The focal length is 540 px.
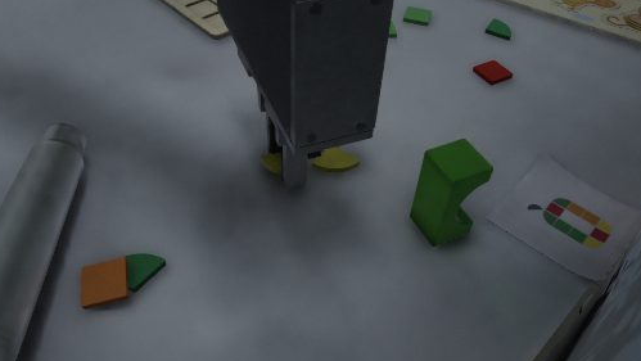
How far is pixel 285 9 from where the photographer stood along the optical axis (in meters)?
0.221

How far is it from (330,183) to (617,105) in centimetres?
26.9

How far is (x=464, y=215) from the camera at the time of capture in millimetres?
349

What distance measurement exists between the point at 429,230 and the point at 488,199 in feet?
0.209

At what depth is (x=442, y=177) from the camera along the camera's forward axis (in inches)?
12.19

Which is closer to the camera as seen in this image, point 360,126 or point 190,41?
point 360,126

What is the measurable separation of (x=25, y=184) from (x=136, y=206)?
6.7cm

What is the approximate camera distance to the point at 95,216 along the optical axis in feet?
1.164

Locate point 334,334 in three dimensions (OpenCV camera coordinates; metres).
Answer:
(0.008, 0.087, 0.302)

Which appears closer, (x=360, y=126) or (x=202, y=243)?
(x=360, y=126)

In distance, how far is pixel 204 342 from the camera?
296 millimetres

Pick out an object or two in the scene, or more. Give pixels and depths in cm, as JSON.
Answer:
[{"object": "silver microphone", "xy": [1, 316], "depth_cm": 26.2}, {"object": "white pattern card", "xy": [564, 206], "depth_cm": 37.5}, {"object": "orange square tile", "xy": [98, 283], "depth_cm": 31.1}]

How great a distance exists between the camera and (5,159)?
38.8 centimetres

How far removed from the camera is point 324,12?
8.46 inches

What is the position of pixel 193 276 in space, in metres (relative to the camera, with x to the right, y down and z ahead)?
(-0.076, 0.058, 0.325)

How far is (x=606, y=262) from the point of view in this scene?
33.7 cm

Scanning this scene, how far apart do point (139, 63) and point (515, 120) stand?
326 millimetres

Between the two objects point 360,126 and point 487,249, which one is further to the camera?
point 487,249
